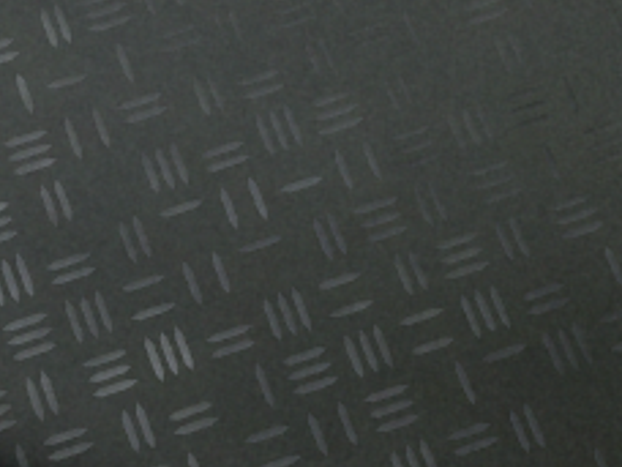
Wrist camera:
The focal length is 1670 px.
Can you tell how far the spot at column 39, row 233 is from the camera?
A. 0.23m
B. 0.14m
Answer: A.
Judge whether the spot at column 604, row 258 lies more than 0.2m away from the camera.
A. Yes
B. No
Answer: A.
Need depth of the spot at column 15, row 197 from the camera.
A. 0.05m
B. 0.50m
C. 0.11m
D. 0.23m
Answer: D.
